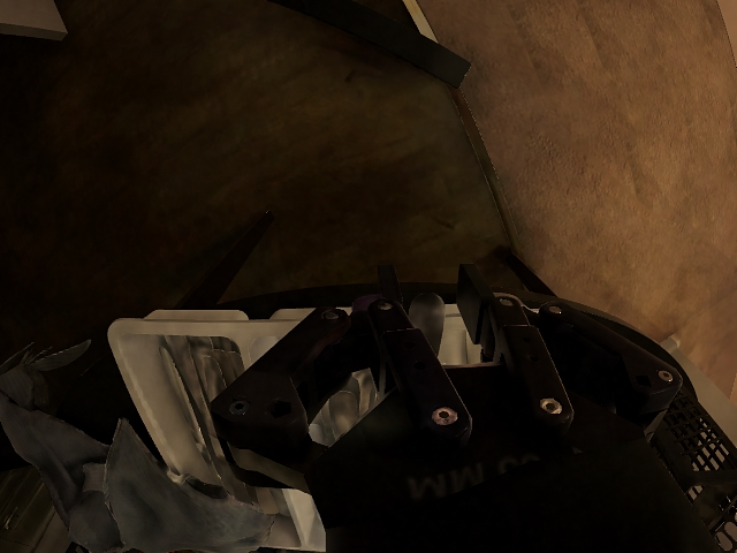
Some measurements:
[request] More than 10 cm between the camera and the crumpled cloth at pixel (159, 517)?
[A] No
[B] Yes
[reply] [B]
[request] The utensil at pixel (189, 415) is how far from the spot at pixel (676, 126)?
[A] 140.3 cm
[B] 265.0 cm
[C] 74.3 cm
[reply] [A]
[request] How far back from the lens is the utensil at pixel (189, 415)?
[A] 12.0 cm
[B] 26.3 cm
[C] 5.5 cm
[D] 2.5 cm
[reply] [B]
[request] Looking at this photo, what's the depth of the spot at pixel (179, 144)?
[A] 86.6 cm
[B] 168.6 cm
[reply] [A]
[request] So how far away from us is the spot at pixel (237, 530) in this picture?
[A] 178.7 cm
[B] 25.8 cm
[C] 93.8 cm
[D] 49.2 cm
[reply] [B]
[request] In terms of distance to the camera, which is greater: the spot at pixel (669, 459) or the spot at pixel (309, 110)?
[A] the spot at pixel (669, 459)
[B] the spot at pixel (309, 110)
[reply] [B]
